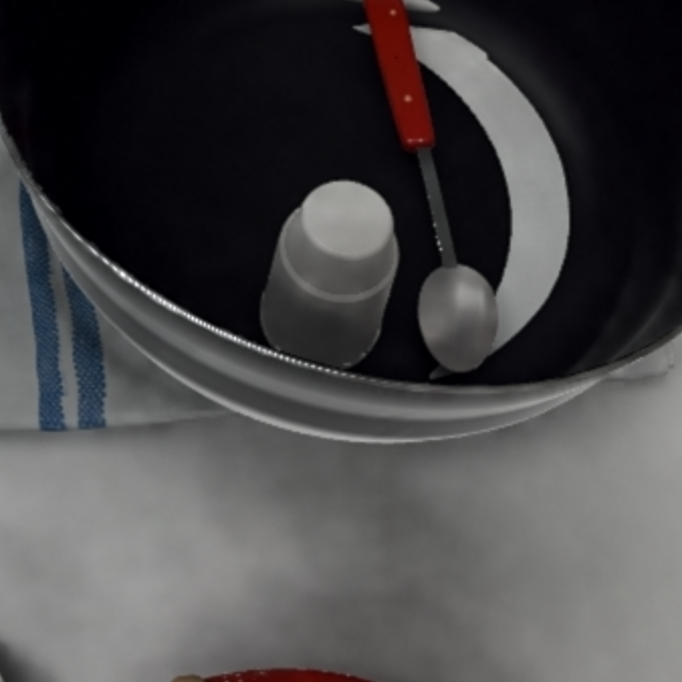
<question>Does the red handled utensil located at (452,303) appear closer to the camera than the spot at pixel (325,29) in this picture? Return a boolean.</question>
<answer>true</answer>
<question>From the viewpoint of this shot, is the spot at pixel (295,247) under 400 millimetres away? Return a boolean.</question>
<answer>true</answer>
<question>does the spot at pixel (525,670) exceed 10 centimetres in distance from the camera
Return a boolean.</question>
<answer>true</answer>
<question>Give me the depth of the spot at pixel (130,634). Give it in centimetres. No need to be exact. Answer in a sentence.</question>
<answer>The camera is separated from the spot at pixel (130,634) by 23 centimetres.</answer>
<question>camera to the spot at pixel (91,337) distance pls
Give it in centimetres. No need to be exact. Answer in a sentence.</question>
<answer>The depth of the spot at pixel (91,337) is 25 centimetres.</answer>
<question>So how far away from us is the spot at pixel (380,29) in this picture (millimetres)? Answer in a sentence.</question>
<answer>The camera sees the spot at pixel (380,29) at a depth of 304 millimetres.</answer>
